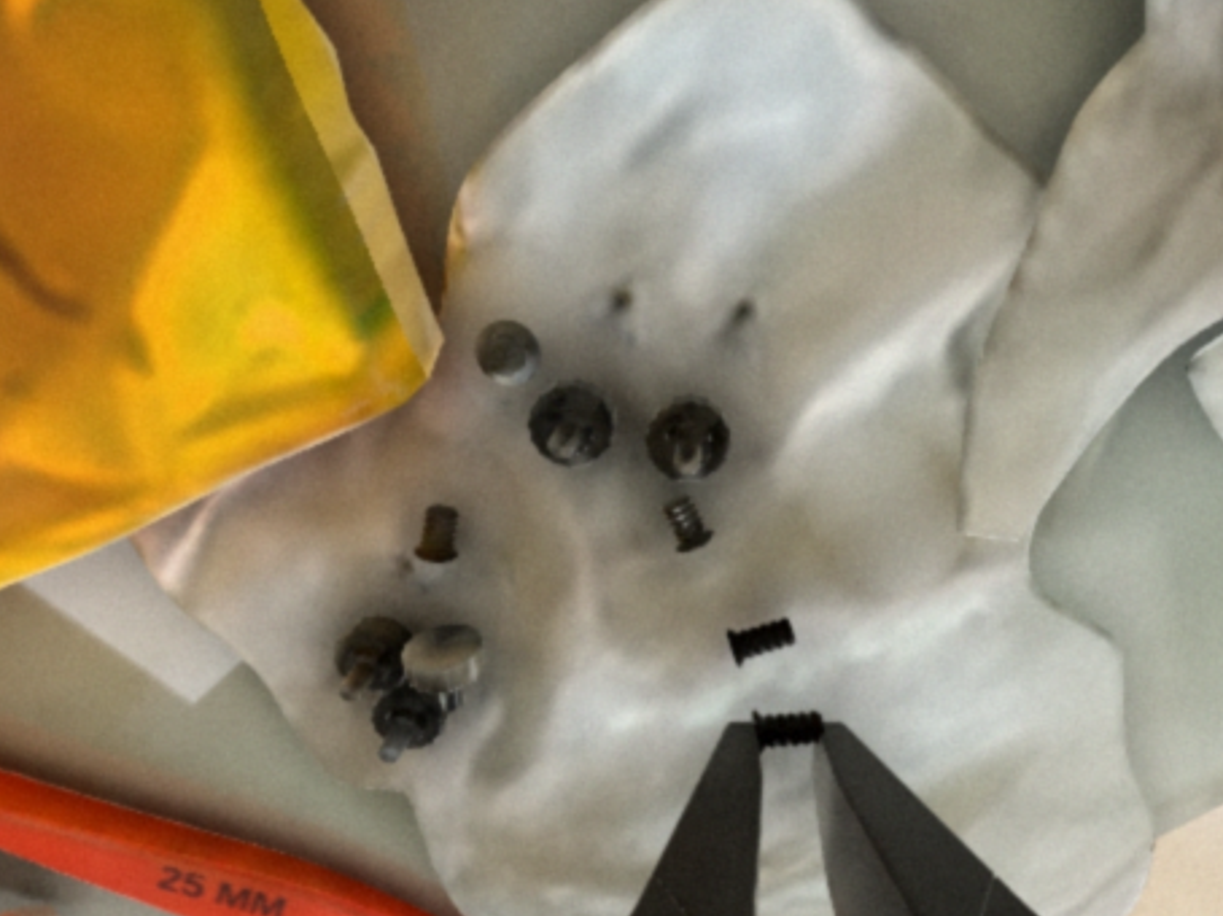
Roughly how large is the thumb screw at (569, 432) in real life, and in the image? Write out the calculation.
Physical span: about 1.2 cm
Edge pixels: (562, 465), (583, 379)
Apparent span = sqrt((583 - 562)^2 + (465 - 379)^2) = 89 px
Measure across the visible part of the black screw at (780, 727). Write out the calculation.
Physical span: about 1.0 cm
Edge pixels: (754, 731), (824, 722)
Apparent span = sqrt((824 - 754)^2 + (731 - 722)^2) = 71 px
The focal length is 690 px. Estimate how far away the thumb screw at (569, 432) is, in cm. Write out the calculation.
Depth = focal length * physical span / apparent span = 690 * 1.2 / 89 = 9.3 cm
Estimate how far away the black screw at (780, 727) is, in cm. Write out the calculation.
Depth = focal length * physical span / apparent span = 690 * 1.0 / 71 = 9.7 cm
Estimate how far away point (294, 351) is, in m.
0.078
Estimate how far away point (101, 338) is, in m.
0.075
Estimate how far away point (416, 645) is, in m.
0.105
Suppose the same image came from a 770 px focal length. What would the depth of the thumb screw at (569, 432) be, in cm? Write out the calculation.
Depth = focal length * physical span / apparent span = 770 * 1.2 / 89 = 10.4 cm
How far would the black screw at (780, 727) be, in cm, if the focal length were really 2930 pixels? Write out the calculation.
Depth = focal length * physical span / apparent span = 2930 * 1.0 / 71 = 41.3 cm
